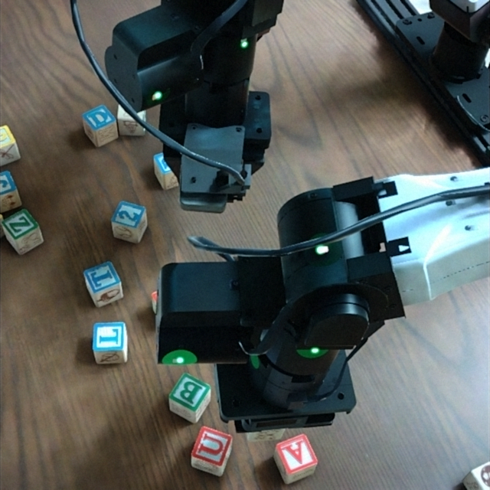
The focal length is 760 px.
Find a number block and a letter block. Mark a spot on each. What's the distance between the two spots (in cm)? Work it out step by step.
Number block: pixel (136, 220), depth ≈ 82.7 cm
Letter block: pixel (104, 127), depth ≈ 90.3 cm
Difference across the image ≈ 12.3 cm
Depth difference = 90.3 - 82.7 = 7.6 cm
Distance = √(difference across the image² + depth difference²) = √(12.3² + 7.6²) = 14.5 cm
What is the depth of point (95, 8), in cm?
106.4
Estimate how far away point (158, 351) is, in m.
0.472
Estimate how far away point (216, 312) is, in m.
0.456
